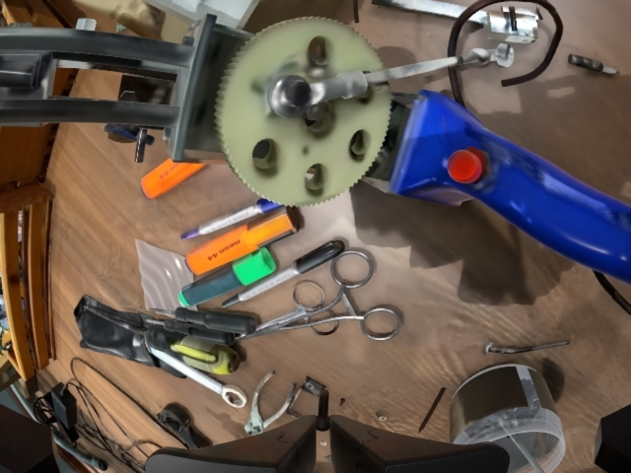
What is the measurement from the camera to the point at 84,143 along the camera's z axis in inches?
12.12

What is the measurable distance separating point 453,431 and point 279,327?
7.08 inches

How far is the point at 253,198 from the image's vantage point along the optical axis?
262 mm

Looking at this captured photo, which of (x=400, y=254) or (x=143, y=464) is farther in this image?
(x=143, y=464)

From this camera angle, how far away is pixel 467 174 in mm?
109

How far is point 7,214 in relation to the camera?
0.280 metres

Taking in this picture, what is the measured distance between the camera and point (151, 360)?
36.1cm

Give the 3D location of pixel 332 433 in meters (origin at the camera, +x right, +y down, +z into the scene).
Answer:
(0.006, 0.070, 0.100)

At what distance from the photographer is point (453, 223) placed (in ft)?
0.725

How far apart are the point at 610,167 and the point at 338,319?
0.257 metres

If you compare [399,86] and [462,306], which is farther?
[462,306]

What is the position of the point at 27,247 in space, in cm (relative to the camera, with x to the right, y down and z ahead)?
(-42.1, 1.7, 33.8)

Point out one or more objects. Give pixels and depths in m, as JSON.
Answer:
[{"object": "steel pliers", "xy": [253, 422], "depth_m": 0.333}, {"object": "silver marker", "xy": [264, 285], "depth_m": 0.270}, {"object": "wooden crate", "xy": [35, 242], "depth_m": 0.353}, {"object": "orange highlighter", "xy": [268, 233], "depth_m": 0.247}, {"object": "silver ring wrench", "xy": [198, 376], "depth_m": 0.344}]

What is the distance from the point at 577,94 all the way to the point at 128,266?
1.528 feet

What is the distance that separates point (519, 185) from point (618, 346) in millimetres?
257

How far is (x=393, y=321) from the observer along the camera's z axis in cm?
25.7

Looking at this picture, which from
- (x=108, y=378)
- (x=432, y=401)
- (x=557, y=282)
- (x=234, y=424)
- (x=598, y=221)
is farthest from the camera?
(x=108, y=378)

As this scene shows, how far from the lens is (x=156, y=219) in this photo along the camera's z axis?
300 millimetres
